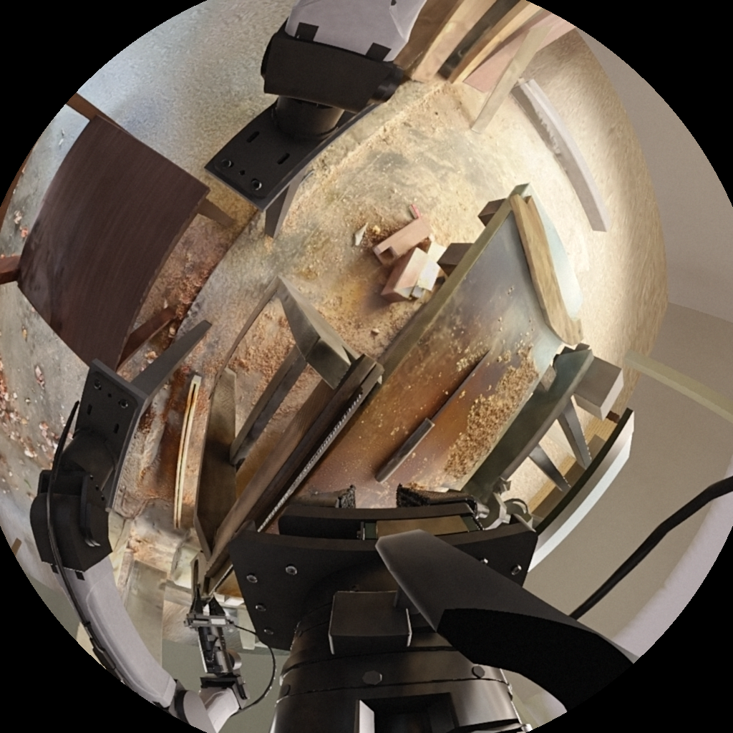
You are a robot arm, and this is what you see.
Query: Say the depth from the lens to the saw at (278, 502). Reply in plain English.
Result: Estimated at 31.8 cm.
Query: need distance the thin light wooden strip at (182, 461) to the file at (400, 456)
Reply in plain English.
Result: Around 121.1 cm, point to point.
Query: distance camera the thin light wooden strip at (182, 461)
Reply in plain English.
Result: Around 106.8 cm.
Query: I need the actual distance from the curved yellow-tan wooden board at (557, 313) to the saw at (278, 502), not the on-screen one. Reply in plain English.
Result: 55.4 cm or so.
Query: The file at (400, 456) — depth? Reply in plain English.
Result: 37.6 cm.
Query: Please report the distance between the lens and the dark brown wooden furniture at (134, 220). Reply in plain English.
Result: The camera is 36.8 cm from the dark brown wooden furniture at (134, 220).
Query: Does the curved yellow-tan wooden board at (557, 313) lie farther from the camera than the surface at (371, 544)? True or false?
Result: True
